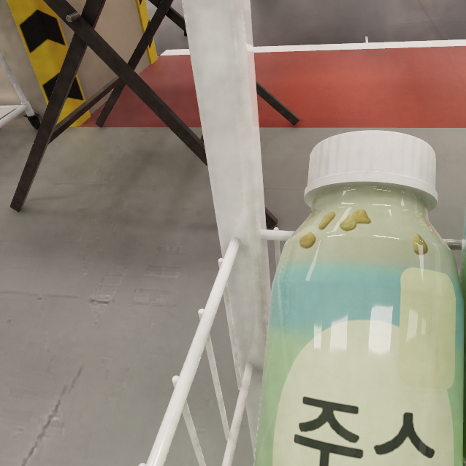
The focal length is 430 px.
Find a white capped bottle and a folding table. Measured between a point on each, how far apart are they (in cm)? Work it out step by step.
White capped bottle: at (346, 300), depth ≈ 10.3 cm
Folding table: at (62, 88), depth ≈ 83.2 cm
Difference across the image ≈ 49.8 cm
Depth difference = 83.2 - 10.3 = 72.9 cm
Straight-line distance = √(difference across the image² + depth difference²) = √(49.8² + 72.9²) = 88.3 cm
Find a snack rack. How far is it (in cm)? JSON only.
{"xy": [226, 93], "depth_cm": 12.2}
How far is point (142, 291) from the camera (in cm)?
81.0
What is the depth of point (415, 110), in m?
1.362
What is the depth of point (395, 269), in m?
0.104
